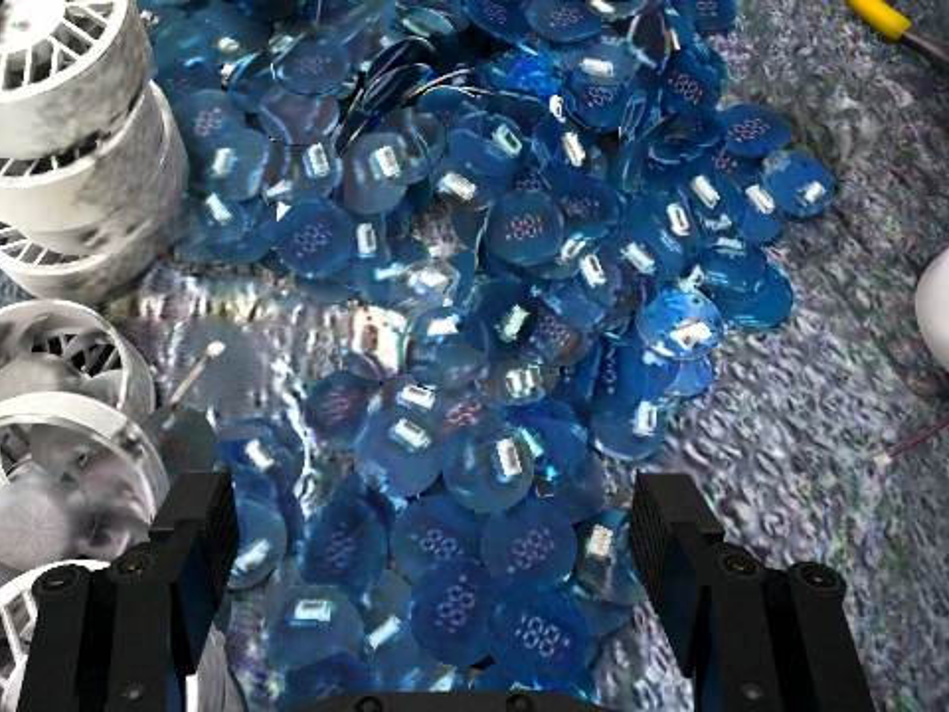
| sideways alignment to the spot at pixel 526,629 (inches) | 1.3 right |
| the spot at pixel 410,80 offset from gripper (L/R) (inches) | 0.2 left |
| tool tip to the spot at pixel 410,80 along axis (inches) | 8.3 |
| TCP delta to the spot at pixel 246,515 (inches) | 2.5 left; 3.3 down; 4.1 forward |
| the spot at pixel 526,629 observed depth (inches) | 9.4 |
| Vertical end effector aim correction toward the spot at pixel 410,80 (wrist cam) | up |
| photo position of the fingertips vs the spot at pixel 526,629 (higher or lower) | higher |
